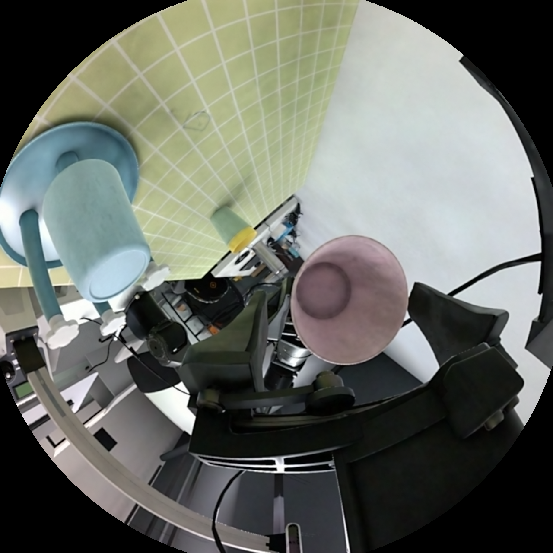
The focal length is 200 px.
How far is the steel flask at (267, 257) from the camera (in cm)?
115.8
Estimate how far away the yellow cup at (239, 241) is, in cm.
45.8
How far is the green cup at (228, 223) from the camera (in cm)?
46.4
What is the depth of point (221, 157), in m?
0.28
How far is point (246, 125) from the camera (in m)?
0.25
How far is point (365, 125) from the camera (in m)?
0.31
